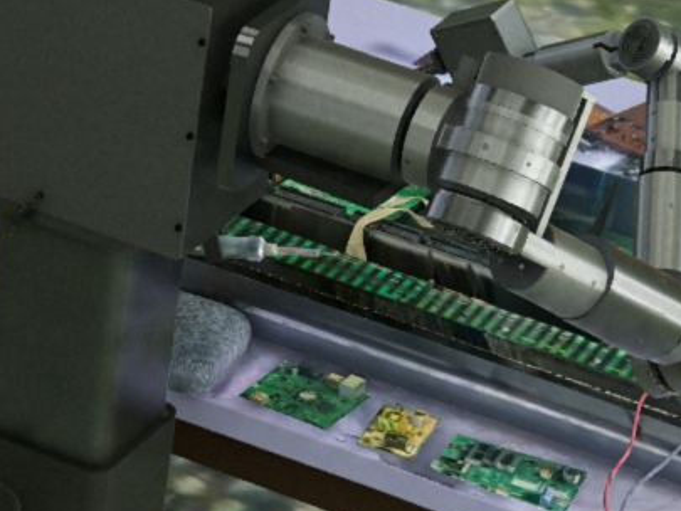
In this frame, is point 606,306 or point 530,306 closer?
point 606,306

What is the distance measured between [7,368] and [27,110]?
0.918 ft

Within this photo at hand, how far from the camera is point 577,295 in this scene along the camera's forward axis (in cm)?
401.1

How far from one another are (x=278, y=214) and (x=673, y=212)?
1.905 ft

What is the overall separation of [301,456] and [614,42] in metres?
0.516

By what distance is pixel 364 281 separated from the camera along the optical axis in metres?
4.604

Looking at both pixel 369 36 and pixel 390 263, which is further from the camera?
pixel 369 36

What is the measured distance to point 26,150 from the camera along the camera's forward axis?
4068mm

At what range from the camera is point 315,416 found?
446.0cm

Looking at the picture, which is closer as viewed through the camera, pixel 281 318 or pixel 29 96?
pixel 29 96

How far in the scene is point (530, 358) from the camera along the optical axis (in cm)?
453.4

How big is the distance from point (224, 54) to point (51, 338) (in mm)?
354

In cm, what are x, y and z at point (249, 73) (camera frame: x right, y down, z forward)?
(-8.0, -16.1, 394.1)

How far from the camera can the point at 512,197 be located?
12.795ft

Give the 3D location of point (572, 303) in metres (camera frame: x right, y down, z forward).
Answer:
(0.209, 0.043, 4.016)

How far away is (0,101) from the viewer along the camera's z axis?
4060 mm

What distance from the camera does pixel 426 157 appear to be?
3.926 m
